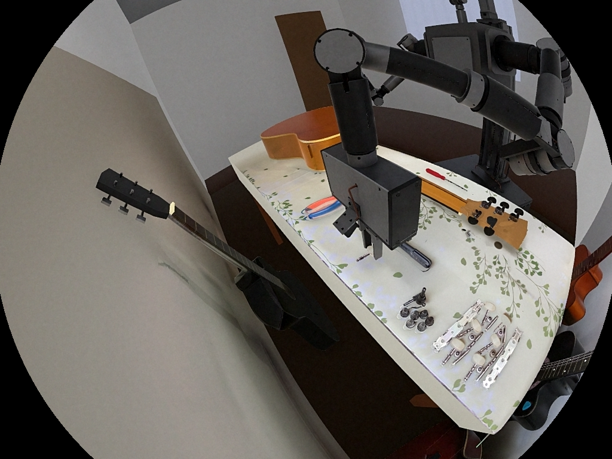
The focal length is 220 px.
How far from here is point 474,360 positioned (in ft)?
0.626

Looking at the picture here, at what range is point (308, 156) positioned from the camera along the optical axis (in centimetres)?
64.1

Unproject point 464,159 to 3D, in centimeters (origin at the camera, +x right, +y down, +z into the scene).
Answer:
(94.5, -41.5, 99.4)

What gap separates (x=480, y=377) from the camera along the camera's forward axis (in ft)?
0.558

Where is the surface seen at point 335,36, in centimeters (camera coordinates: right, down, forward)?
(2.8, -18.1, 14.4)

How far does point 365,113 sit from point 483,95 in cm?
14.7

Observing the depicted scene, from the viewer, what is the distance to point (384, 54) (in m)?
0.163

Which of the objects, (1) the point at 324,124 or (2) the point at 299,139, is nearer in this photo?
(2) the point at 299,139

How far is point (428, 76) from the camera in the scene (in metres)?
0.163

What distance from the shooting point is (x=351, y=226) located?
11.26 inches

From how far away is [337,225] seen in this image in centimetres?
29.6

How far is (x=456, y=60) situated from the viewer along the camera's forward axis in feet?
1.503

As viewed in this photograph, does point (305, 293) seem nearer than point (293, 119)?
No

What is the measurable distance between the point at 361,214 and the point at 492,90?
233mm

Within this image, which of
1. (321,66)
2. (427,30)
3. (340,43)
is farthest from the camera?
(427,30)

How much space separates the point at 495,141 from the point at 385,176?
103.1 cm

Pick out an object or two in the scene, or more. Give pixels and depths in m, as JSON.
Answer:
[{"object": "metal tuner strip", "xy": [471, 315], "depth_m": 0.238}, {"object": "black guitar", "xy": [265, 283], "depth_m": 0.613}, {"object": "black handled screwdriver", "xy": [419, 256], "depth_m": 0.332}]

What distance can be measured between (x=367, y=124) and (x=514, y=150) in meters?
0.288
